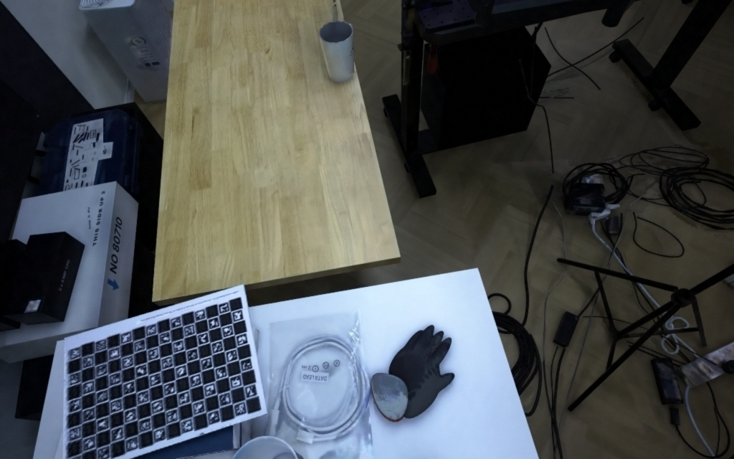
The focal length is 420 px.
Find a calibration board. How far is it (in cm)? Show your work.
Position in the image: (173, 387)
Edges: (63, 408), (256, 350)
Apparent size = √((256 − 63)² + (408 − 350)²) = 202 px
Actual size ≈ 29.7 cm
Distance from the camera = focal length × actual size / apparent size = 420 × 29.7 / 202 = 61.8 cm
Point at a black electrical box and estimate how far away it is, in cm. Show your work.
Position in the image: (591, 199)
Edges: (568, 214), (605, 191)
Apparent size = √((605 − 568)² + (214 − 191)²) = 44 px
Actual size ≈ 15.8 cm
Distance from the camera = focal length × actual size / apparent size = 420 × 15.8 / 44 = 150.8 cm
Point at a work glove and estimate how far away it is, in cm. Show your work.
Position in the image: (407, 370)
Edges: (380, 412), (451, 340)
Apparent size = √((451 − 380)² + (412 − 340)²) = 101 px
Actual size ≈ 16.7 cm
Distance from the camera = focal length × actual size / apparent size = 420 × 16.7 / 101 = 69.4 cm
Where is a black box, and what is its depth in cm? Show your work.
Position in the image: (51, 262)
Edges: (30, 324), (63, 231)
Apparent size = √((63 − 30)² + (324 − 231)²) = 99 px
Actual size ≈ 22.3 cm
Distance from the camera = focal length × actual size / apparent size = 420 × 22.3 / 99 = 94.6 cm
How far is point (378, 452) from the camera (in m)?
0.657
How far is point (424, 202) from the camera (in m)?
1.716
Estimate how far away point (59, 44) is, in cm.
162.7
